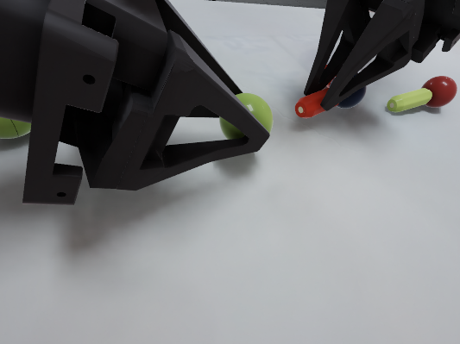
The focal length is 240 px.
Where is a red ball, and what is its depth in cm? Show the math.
Position in the image: (442, 96)
Edge pixels: (437, 76), (443, 106)
Size in the image = √((443 - 437)² + (106 - 76)²) = 31 px
Real size ≈ 3.3 cm
Distance = focal length × real size / size in the image = 240 × 3.3 / 31 = 25.5 cm
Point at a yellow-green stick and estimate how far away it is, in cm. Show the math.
Position in the image: (414, 96)
Edge pixels: (386, 106), (432, 94)
Size in the image = √((432 - 386)² + (106 - 94)²) = 48 px
Real size ≈ 5.1 cm
Distance = focal length × real size / size in the image = 240 × 5.1 / 48 = 25.5 cm
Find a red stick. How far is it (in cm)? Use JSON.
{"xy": [310, 103], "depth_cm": 19.1}
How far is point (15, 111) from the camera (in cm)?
7.8
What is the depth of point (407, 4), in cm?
14.3
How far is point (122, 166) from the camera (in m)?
0.09
